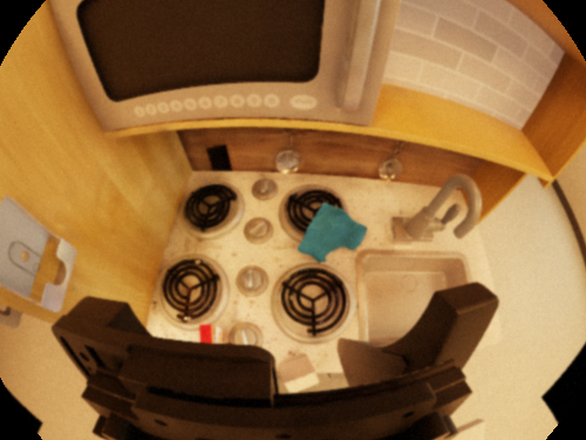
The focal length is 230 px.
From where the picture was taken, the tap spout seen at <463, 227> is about 25.3 cm away.
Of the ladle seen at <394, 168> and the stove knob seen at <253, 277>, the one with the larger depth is the ladle.
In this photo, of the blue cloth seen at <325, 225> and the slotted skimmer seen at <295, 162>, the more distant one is the slotted skimmer.
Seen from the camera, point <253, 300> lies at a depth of 34.7 cm.
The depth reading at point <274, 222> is 42.4 cm.
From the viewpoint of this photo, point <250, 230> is 39.5 cm away.
